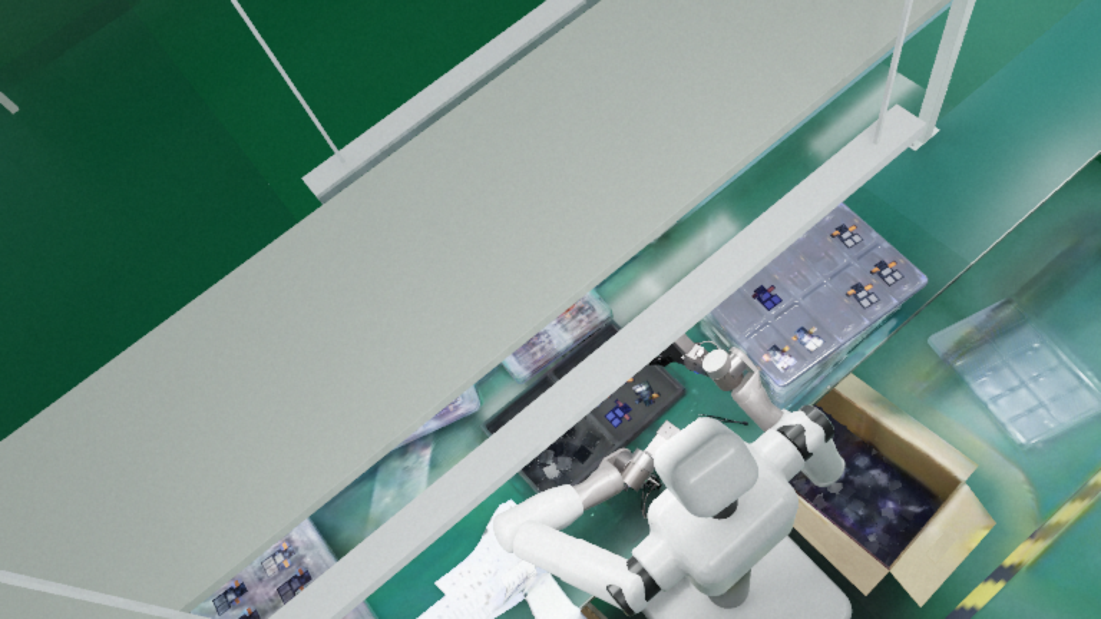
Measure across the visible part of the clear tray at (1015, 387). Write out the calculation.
Actual size: about 33.1 cm
Edge pixels: (982, 401), (1052, 341)
Size in the image = sqrt((1052 - 982)^2 + (401 - 341)^2) = 92 px
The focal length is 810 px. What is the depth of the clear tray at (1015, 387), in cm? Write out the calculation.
Depth = focal length * actual size / size in the image = 810 * 33.1 / 92 = 291.4 cm
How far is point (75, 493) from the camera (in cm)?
148.0
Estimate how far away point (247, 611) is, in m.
2.16
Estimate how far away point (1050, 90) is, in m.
2.46
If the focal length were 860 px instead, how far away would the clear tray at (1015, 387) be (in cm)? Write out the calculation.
Depth = focal length * actual size / size in the image = 860 * 33.1 / 92 = 309.4 cm
